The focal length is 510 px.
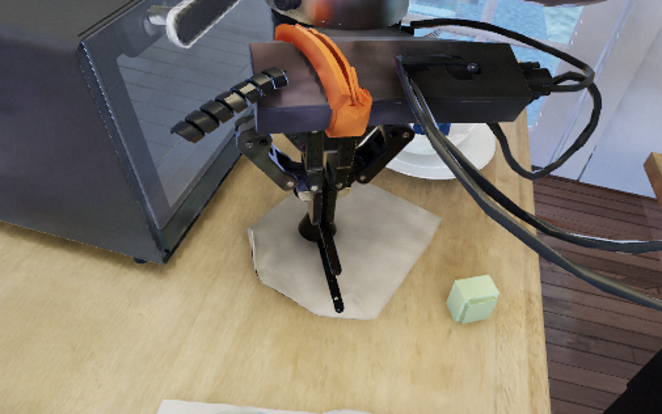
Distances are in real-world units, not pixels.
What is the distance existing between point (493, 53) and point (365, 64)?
0.233ft

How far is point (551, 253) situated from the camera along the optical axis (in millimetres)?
188

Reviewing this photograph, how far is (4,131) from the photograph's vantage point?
35.4cm

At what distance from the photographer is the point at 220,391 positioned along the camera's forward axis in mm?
367

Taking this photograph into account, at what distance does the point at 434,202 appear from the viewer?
524 mm

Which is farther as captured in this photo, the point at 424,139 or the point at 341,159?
the point at 424,139

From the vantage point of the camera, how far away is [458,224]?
1.650 feet

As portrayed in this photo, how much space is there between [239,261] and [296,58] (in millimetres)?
253

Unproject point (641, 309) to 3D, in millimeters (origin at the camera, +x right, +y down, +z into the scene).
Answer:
(1002, 331, 1579)

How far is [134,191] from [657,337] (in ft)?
5.472

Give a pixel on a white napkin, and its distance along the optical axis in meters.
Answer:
(363, 222), 0.493 meters

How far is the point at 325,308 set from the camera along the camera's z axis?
41.8 centimetres

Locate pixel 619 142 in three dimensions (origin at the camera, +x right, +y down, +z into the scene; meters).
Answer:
(1.106, -0.249, 1.874)

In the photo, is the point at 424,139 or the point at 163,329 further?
the point at 424,139

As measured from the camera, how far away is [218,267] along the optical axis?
445 millimetres

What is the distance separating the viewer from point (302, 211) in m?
0.496

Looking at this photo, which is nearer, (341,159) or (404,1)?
(404,1)

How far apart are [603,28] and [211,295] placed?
1702 mm
